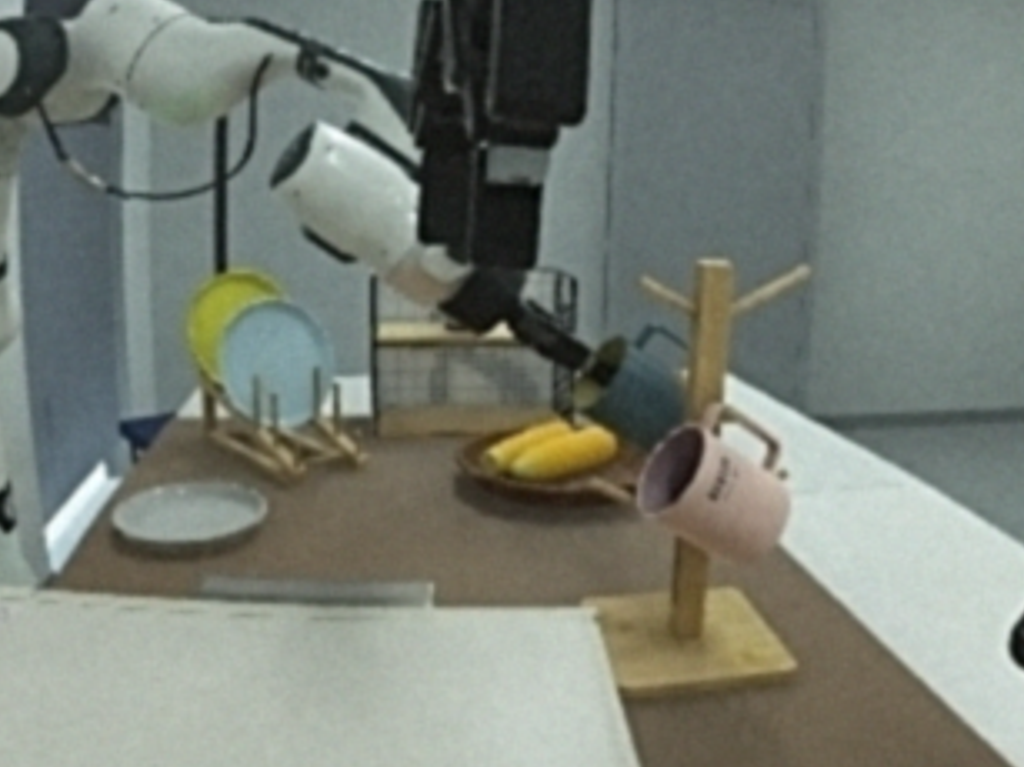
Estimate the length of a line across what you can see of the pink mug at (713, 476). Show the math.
True span ~ 11.5 cm
Opposite edges: (661, 446), (787, 518)
Apparent span = sqrt((787 - 661)**2 + (518 - 446)**2) = 145 px
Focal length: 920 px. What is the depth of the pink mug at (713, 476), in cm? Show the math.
Depth = focal length * true span / apparent span = 920 * 11.5 / 145 = 73.0 cm
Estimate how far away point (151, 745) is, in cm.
30.5
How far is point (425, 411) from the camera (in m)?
1.51
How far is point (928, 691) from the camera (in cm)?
72.3
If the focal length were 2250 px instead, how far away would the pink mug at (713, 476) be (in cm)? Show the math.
Depth = focal length * true span / apparent span = 2250 * 11.5 / 145 = 178.4 cm
